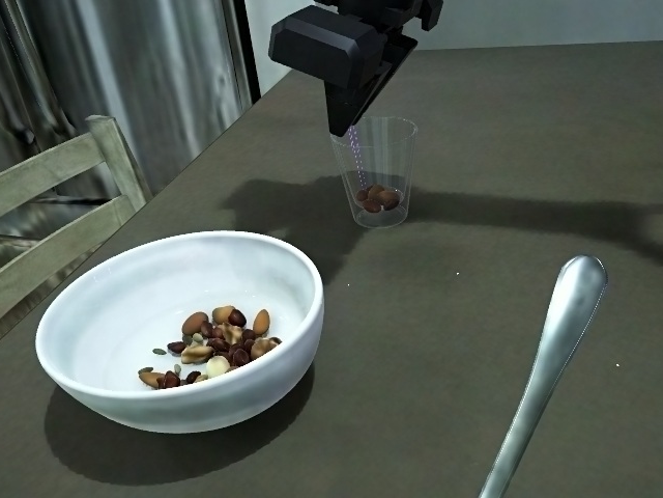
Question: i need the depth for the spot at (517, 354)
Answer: 41.0 cm

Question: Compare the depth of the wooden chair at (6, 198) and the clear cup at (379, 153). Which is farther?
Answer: the wooden chair

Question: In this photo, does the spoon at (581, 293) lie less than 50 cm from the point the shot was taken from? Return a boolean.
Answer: true

